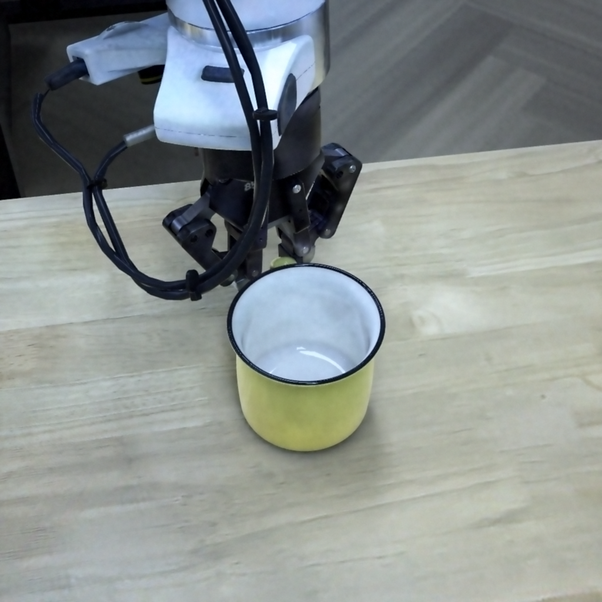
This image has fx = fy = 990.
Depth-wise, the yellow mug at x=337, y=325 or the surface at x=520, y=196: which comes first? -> the yellow mug at x=337, y=325
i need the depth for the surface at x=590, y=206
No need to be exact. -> approx. 79 cm
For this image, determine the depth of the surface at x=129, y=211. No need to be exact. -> approx. 78 cm
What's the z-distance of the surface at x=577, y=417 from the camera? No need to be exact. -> approx. 66 cm
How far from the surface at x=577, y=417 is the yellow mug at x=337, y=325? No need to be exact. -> approx. 17 cm
